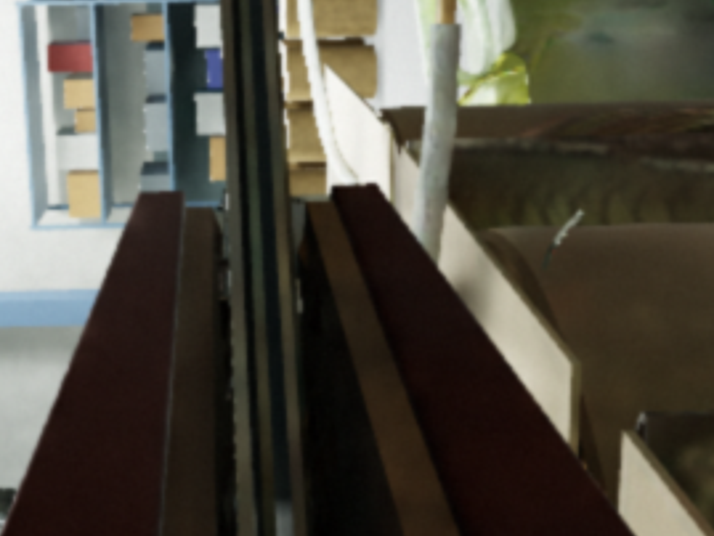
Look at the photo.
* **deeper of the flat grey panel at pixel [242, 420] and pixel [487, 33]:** Pixel [487, 33].
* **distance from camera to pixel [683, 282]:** 0.327m.
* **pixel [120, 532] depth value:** 0.035m.
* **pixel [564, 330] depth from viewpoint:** 0.306m.
